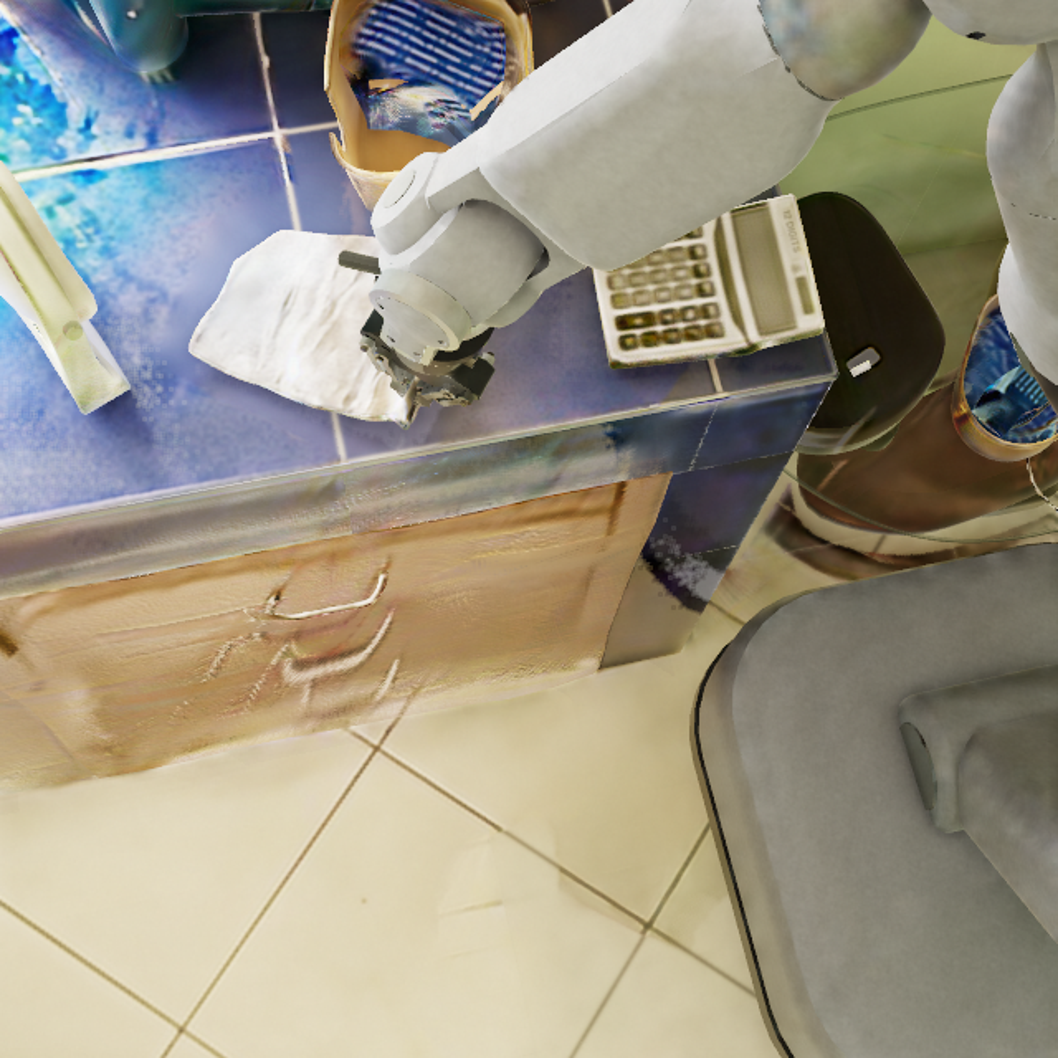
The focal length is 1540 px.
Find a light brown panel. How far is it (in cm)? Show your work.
Pixel: (486, 595)
Opposite edges: (9, 696), (628, 579)
Size in pixels = √((628 - 9)² + (696 - 579)²) = 630 px
True size ≈ 63.6 cm
Distance from the camera = focal length · true size / size in pixels = 1540 · 63.6 / 630 = 155.5 cm
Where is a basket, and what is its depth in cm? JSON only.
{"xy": [1007, 450], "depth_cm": 162.1}
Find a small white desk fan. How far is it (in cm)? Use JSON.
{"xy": [40, 295], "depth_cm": 101.7}
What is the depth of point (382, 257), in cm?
86.7
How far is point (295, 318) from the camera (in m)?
1.210
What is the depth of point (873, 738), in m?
1.725
